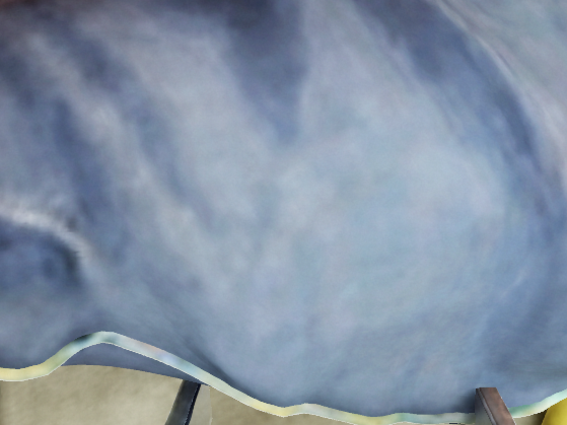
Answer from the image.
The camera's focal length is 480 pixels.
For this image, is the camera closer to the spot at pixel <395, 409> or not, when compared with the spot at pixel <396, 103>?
No.
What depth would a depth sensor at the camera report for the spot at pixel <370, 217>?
About 4.3 inches from the camera.
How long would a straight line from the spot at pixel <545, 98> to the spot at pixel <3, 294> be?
About 5.1 inches, straight-line.
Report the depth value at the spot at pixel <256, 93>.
Estimated at 4.4 inches.
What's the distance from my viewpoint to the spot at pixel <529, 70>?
I'd estimate 4.6 inches.
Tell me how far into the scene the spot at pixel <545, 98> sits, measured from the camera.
Somewhere near 4.4 inches.
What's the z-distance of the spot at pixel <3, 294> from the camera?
4.1 inches.
